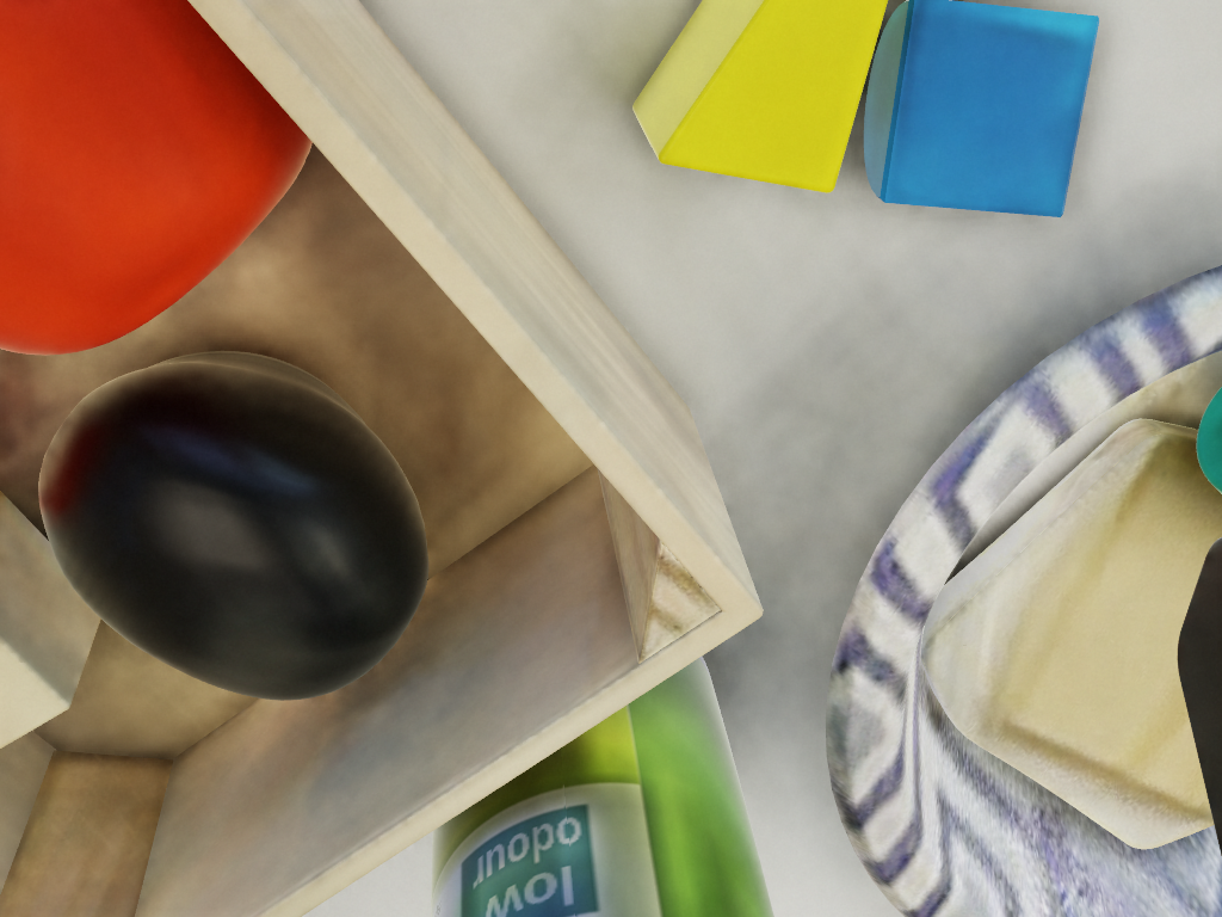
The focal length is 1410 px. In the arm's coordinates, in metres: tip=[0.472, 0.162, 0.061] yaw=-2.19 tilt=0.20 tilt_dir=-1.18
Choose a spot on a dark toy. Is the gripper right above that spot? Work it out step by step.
Dark toy: pixel (207, 459)
Where the gripper would land: (475, 74)
Offset right in the picture ~ -0.036 m
Offset up in the picture ~ -0.037 m
Picture right, in the arm's axes = (cos(yaw), sin(yaw)) = (cos(-2.19), sin(-2.19)) = (-0.580, -0.814)
Picture up, in the arm's axes = (-sin(yaw), cos(yaw)) = (0.814, -0.580)
Move = offset right * picture right + offset up * picture up = -0.036 * (-0.580, -0.814) + (-0.037) * (0.814, -0.580) = (-0.009, 0.051) m
Target = tip + move = (0.472, 0.162) + (-0.009, 0.051) = (0.463, 0.213) m
Length of the move = sqrt((-0.009)**2 + 0.051**2) = 0.052 m
Lined up (within 0.02 m)? 0.052 >= 0.02, so no
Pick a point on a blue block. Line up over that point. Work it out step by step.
Blue block: pixel (988, 72)
Where the gripper would land: (475, 74)
Offset right in the picture ~ 0.073 m
Offset up in the picture ~ 0.002 m
Picture right, in the arm's axes = (cos(yaw), sin(yaw)) = (cos(-2.19), sin(-2.19)) = (-0.580, -0.814)
Picture up, in the arm's axes = (-sin(yaw), cos(yaw)) = (0.814, -0.580)
Move = offset right * picture right + offset up * picture up = 0.073 * (-0.580, -0.814) + 0.002 * (0.814, -0.580) = (-0.041, -0.061) m
Target = tip + move = (0.472, 0.162) + (-0.041, -0.061) = (0.431, 0.101) m
Length of the move = sqrt((-0.041)**2 + (-0.061)**2) = 0.073 m
Lined up already (within 0.02 m)? 0.073 >= 0.02, so no
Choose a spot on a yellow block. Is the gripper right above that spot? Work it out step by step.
Yellow block: pixel (787, 121)
Where the gripper would land: (475, 74)
Offset right in the picture ~ 0.041 m
Offset up in the picture ~ 0.000 m
Picture right, in the arm's axes = (cos(yaw), sin(yaw)) = (cos(-2.19), sin(-2.19)) = (-0.580, -0.814)
Picture up, in the arm's axes = (-sin(yaw), cos(yaw)) = (0.814, -0.580)
Move = offset right * picture right + offset up * picture up = 0.041 * (-0.580, -0.814) + 0.000 * (0.814, -0.580) = (-0.024, -0.033) m
Target = tip + move = (0.472, 0.162) + (-0.024, -0.033) = (0.448, 0.129) m
Length of the move = sqrt((-0.024)**2 + (-0.033)**2) = 0.041 m
Lined up (within 0.02 m)? 0.041 >= 0.02, so no
